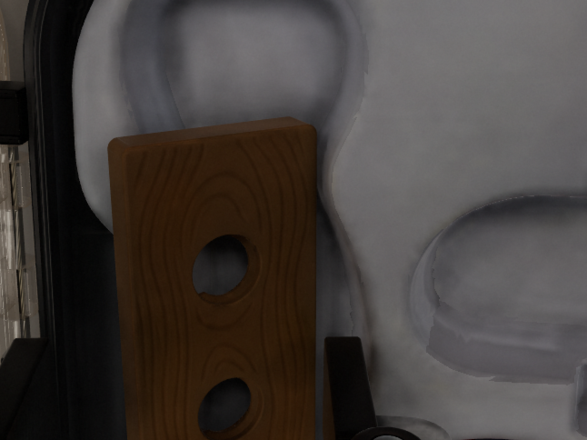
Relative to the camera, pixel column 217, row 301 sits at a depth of 7.2 inches.
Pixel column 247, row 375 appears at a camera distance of 7.4 inches.
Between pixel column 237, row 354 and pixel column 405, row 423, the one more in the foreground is pixel column 405, row 423.
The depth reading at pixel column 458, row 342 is 7.6 inches.
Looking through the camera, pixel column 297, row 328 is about 7.5 inches away.
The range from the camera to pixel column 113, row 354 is 8.4 inches.
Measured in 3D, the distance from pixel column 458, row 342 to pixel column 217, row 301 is 2.0 inches.
